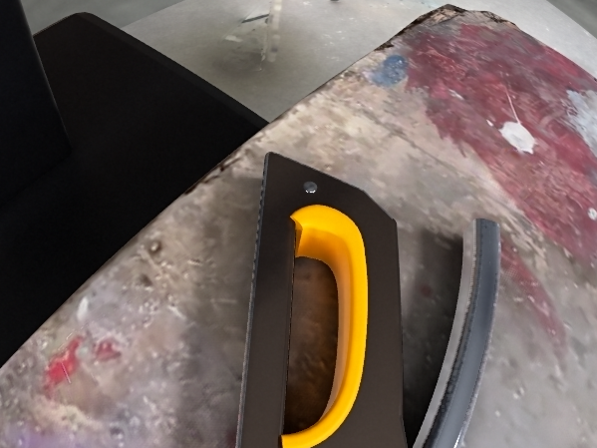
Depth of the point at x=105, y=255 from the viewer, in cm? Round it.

approx. 45 cm

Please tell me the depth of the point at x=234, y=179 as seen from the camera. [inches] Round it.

approx. 9 in

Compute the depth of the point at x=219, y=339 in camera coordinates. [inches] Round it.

approx. 7 in

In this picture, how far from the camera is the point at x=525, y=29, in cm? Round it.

approx. 131 cm

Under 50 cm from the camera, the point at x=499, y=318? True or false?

true

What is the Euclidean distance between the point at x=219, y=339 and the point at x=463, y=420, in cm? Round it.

approx. 10 cm

